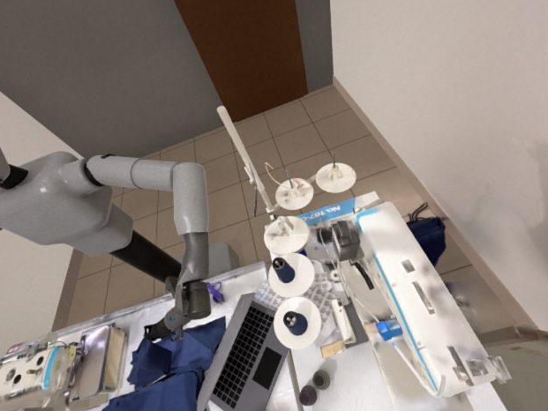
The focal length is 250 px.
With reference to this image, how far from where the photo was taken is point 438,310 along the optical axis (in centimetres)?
50.2

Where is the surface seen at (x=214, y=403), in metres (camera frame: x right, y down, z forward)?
(-0.182, 0.611, 0.750)

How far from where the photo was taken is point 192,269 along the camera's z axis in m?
0.597

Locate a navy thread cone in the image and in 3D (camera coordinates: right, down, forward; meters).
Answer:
(283, 272), at (0.026, 0.184, 0.662)

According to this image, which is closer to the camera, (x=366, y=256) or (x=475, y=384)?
(x=475, y=384)

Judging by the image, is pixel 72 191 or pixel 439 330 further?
pixel 72 191

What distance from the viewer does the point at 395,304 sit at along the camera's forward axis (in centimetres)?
54.9

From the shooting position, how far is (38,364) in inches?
28.78

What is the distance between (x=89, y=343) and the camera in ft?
2.863

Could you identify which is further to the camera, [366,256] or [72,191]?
[72,191]

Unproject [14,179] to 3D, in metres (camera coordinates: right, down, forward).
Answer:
(-0.719, -0.071, 0.678)

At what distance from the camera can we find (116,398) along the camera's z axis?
84.0cm

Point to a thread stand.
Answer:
(289, 237)

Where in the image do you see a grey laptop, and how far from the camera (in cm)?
[240, 386], 75.8 cm

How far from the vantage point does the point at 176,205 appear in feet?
2.054

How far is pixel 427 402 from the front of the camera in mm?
577

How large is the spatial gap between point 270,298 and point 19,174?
849 millimetres

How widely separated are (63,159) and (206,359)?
790 mm

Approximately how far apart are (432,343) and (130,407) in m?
0.922

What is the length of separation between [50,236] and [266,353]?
0.794 metres
